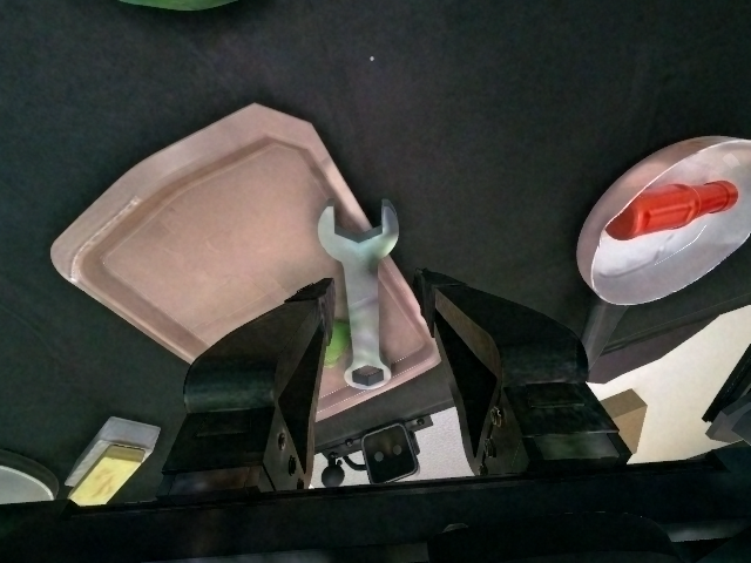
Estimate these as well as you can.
The lateral shift required before the jaws line up with the red toy at x=681, y=211 is 0.186m to the right.
The distance separating the point at x=147, y=357 from the fingertips is 0.181m.
The red toy at x=681, y=211 appears at a camera distance of 0.197m.
In the left-right direction, the point at x=572, y=212 is displaced from the claw by 0.138m to the right.
